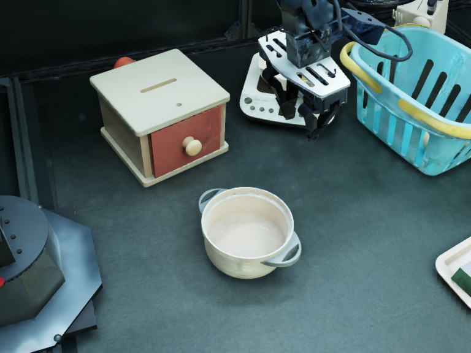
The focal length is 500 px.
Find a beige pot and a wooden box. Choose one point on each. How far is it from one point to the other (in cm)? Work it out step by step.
Beige pot: pixel (241, 229), depth: about 67.6 cm
Wooden box: pixel (170, 105), depth: about 68.8 cm
Gap across the image: about 19.4 cm
Depth gap = 68.8 - 67.6 = 1.2 cm
Distance = sqrt(gap across the image^2 + depth gap^2) = sqrt(19.4^2 + 1.2^2) = 19.4 cm
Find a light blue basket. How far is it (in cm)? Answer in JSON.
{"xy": [411, 115], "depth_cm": 68.7}
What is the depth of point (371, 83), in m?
0.729
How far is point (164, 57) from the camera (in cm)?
77.0
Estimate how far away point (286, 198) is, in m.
0.721
